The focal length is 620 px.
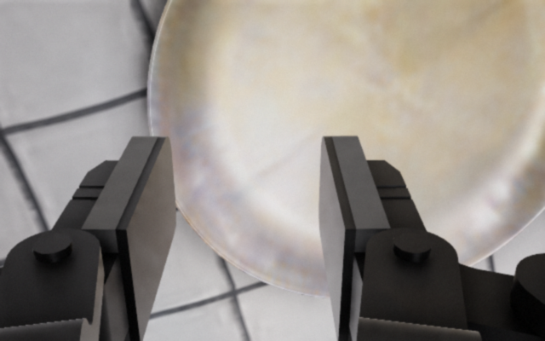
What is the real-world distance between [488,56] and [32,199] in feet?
0.470

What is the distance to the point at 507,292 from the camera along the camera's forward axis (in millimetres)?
83

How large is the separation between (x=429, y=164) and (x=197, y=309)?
3.62 inches

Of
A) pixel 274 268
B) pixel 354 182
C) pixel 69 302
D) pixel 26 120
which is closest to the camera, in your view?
pixel 69 302

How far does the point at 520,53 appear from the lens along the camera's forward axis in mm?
192

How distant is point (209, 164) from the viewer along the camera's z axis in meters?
0.186

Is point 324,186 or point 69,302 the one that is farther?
point 324,186

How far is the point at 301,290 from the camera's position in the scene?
0.205 meters

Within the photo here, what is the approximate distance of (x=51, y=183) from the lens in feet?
0.598

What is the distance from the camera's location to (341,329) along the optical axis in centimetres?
9.8

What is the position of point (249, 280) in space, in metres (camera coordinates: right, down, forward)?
(-0.008, 0.037, 0.212)

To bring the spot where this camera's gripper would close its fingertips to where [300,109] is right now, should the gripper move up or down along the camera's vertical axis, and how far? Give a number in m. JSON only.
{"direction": "up", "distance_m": 0.023}

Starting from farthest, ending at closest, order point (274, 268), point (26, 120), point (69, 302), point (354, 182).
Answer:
point (274, 268), point (26, 120), point (354, 182), point (69, 302)

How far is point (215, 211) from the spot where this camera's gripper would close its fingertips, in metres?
0.070

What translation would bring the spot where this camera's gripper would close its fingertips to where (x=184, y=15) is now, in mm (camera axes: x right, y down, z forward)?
(-18, -45, 40)

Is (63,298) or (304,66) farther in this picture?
(304,66)

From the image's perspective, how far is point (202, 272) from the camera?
20.6cm

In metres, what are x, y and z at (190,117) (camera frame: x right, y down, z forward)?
(-0.023, -0.015, 0.177)

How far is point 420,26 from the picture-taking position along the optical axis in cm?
18.1

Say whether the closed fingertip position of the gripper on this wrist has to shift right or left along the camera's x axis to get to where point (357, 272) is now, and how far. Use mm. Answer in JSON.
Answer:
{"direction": "right", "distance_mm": 17}

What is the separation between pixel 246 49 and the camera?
0.174 m

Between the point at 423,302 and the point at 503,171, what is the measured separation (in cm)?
15.0

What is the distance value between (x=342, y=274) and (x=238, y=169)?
100 mm

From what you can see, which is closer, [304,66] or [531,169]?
[304,66]

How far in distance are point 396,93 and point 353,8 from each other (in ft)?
0.100

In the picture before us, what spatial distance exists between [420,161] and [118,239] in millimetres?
132

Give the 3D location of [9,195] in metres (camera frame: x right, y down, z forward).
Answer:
(-0.076, 0.007, 0.181)
